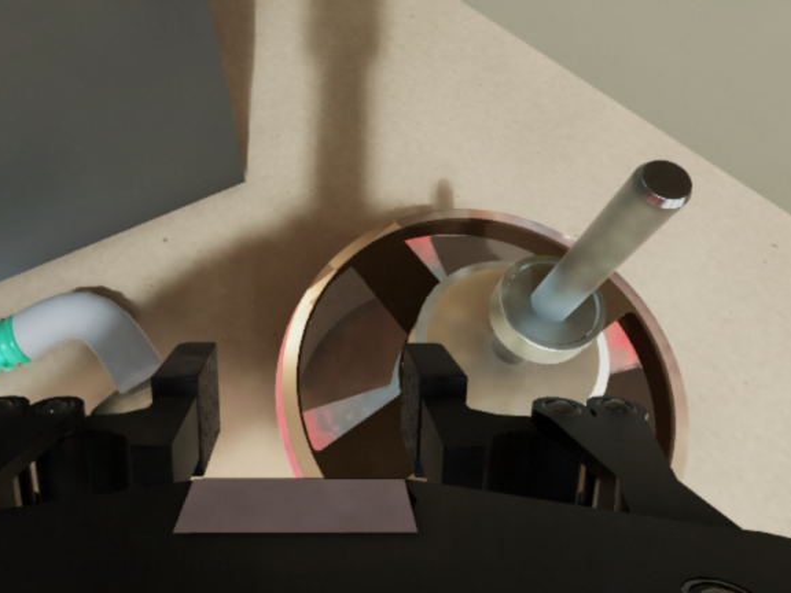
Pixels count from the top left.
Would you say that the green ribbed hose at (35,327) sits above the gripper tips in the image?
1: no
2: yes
2

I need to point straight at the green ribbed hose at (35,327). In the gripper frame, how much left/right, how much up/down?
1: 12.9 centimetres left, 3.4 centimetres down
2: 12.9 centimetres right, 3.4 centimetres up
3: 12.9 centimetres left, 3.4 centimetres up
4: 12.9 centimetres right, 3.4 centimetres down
1

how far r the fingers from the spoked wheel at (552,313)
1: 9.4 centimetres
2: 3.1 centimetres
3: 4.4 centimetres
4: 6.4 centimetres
4

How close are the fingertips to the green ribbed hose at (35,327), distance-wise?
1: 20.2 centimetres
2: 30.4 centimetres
1

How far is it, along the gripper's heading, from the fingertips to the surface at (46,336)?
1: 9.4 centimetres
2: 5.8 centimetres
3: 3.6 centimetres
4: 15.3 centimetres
4

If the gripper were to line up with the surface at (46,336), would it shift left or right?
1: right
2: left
2

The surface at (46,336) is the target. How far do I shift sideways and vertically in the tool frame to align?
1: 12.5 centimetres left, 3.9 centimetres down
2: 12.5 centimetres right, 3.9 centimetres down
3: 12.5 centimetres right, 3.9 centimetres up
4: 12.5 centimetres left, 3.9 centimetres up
1

